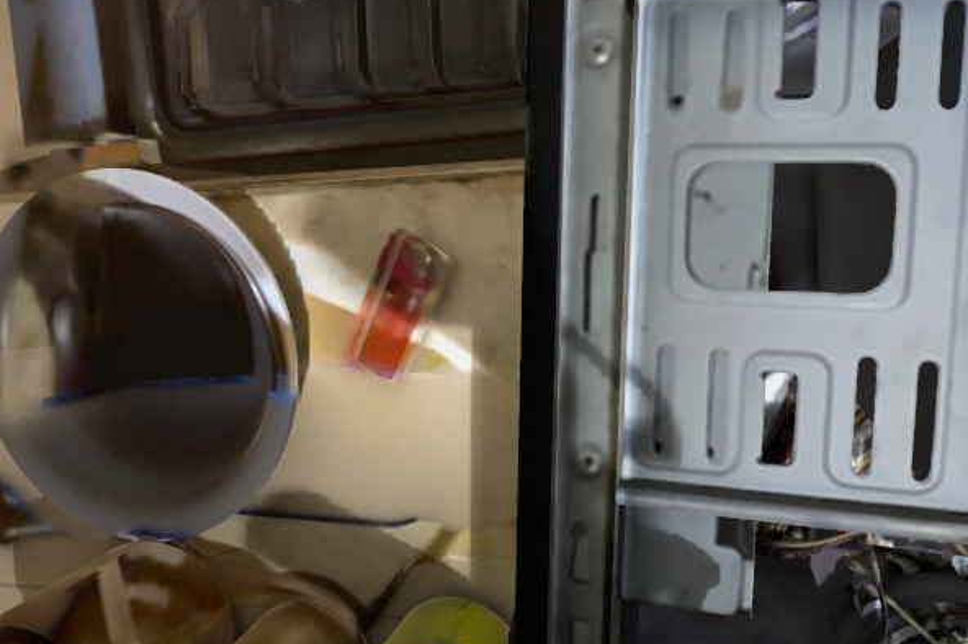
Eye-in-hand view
Q: lateral offset of the round metal dish at (79,329) from the end effector's fingertips. In cm, please. Tell me briefly. -> Something like 29.8 cm to the left.
How far must you still advance to be level with the red lighter at (403,293) in cm? Tell me briefly. -> Close to 13.0 cm.
gripper pushed 7.9 cm where it points... still short of the round metal dish at (79,329)? -> yes
Is the red lighter at (403,293) found on the right side of the jaws from the camera's view? -> no
